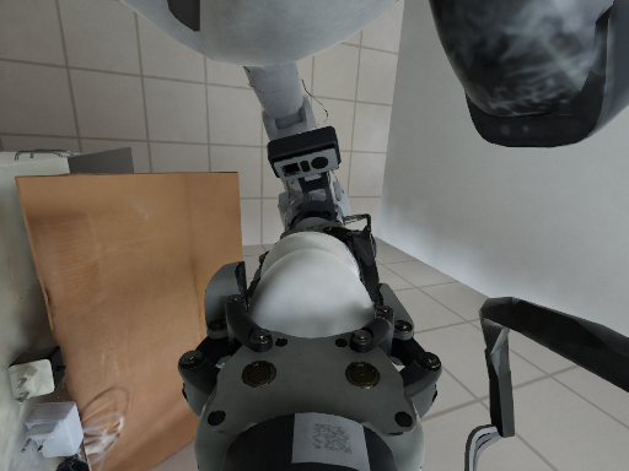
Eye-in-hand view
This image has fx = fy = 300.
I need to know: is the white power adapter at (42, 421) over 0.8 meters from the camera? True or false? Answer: False
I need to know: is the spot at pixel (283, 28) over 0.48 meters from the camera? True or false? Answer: False
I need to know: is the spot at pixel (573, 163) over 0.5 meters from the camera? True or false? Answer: True
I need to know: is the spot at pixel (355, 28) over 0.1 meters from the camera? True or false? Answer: True
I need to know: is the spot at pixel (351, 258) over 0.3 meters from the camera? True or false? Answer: False
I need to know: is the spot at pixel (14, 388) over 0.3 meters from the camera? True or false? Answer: True
